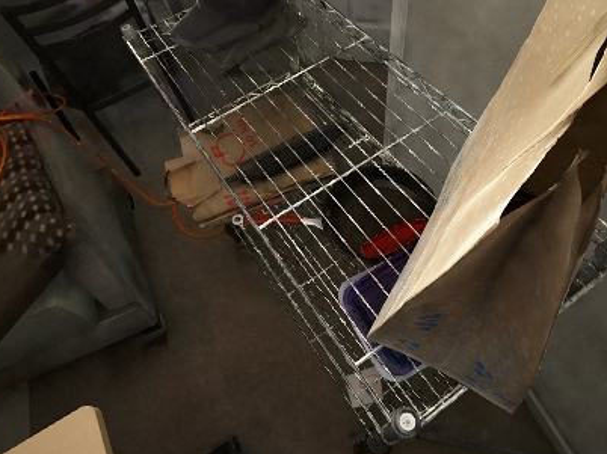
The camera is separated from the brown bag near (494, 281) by 0.4 m.
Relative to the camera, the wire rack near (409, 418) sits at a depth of 0.5 m.
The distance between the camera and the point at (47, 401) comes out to 1.5 m.
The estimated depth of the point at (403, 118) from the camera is 1.4 m.
